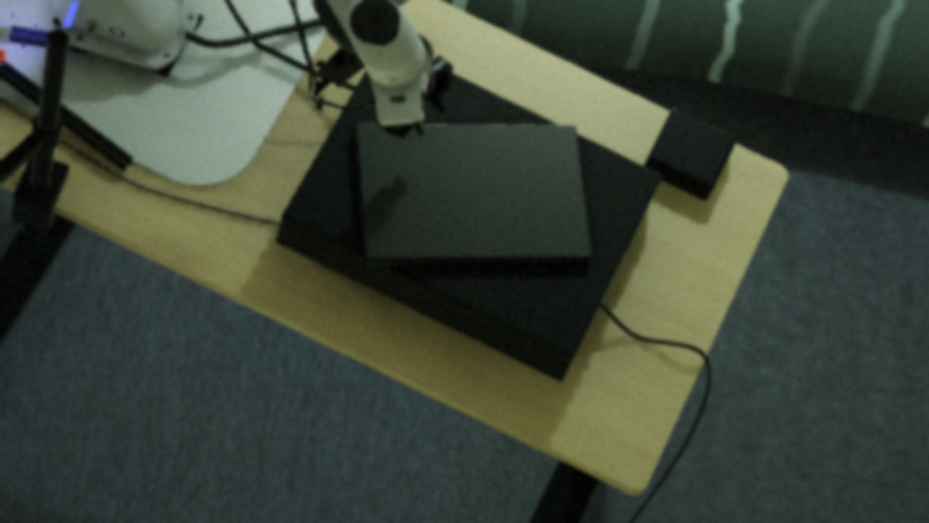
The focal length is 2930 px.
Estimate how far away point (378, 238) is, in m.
4.313
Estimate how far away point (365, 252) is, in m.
4.307
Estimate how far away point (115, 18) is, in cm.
440.9
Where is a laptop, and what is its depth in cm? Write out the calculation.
Position in the image: (483, 197)
Endpoints: (360, 194), (584, 194)
Apparent size = 584 - 360 = 224 px
Real size: about 34.0 cm
Distance = focal length * real size / apparent size = 2930 * 34.0 / 224 = 444.7 cm
